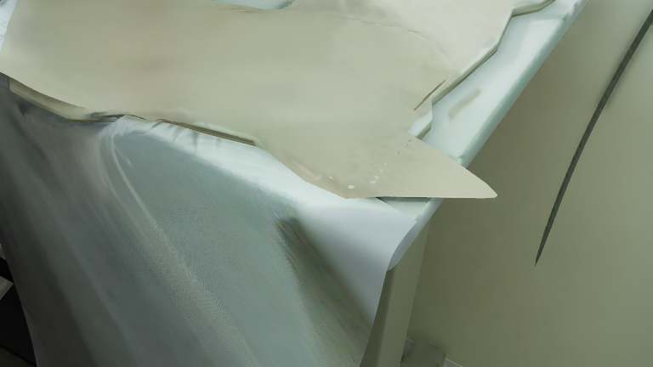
Question: I'd like to know the distance between pixel (47, 138) and the plain beige fabric panel at (323, 75).
Options: 233 millimetres | 135 millimetres
Answer: 233 millimetres

Question: Of pixel (2, 270) and pixel (246, 132), which one is farther from the camera?
Options: pixel (2, 270) | pixel (246, 132)
Answer: pixel (2, 270)

Question: distance camera the plain beige fabric panel at (323, 75)
Options: 292 millimetres | 1886 millimetres | 543 millimetres | 1012 millimetres
Answer: 1012 millimetres

